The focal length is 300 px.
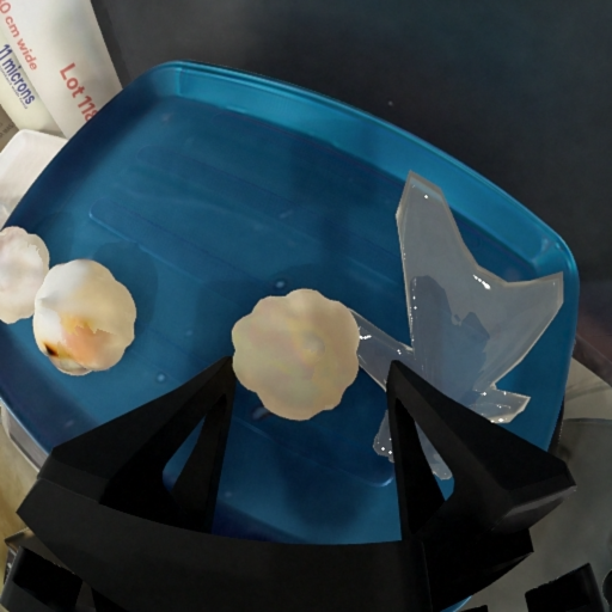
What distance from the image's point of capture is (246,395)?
118 mm

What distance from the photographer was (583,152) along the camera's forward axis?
125 mm

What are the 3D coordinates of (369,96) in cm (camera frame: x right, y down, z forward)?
(4.7, -15.4, 18.3)

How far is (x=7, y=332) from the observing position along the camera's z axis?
0.363ft

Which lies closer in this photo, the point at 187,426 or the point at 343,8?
the point at 187,426

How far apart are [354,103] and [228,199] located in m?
0.137

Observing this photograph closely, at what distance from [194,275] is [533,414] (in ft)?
0.594

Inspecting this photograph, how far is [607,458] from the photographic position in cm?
10.6

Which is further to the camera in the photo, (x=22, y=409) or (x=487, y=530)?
(x=22, y=409)

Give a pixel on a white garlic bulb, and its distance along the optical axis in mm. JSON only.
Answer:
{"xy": [308, 344], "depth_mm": 83}

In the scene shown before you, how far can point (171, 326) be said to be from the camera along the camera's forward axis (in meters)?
0.123

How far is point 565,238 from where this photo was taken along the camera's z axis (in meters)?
0.197

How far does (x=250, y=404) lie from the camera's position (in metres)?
0.117

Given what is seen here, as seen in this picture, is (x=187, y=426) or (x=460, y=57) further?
(x=460, y=57)

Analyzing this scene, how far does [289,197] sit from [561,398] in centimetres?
17.7

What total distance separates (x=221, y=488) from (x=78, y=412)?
0.075 m

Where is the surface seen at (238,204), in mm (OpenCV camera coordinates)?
(-33, -50, 141)

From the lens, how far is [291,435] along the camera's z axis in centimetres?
11.6
